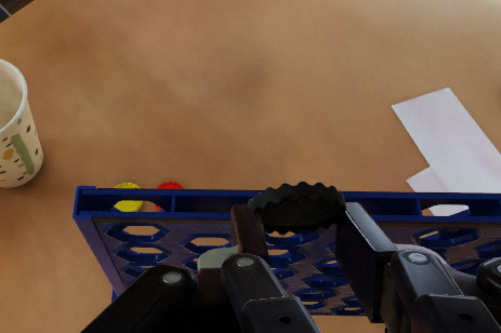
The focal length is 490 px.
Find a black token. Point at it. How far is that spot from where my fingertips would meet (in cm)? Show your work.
Where the fingertips would meet: pixel (293, 230), depth ~ 16.8 cm
Black token: pixel (312, 200), depth ~ 14.9 cm
Forward = object depth - fingertip depth = 14.9 - 16.8 = -1.9 cm
Right of the fingertips ~ 0.1 cm
Down from the fingertips ~ -1.3 cm
Distance = sqrt(forward**2 + right**2 + down**2) = sqrt((-1.9)**2 + 0.1**2 + (-1.3)**2) = 2.3 cm
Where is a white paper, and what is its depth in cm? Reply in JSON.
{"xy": [429, 127], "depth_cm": 50.9}
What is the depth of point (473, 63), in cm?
55.3
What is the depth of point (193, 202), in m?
0.219
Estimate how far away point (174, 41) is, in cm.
57.6
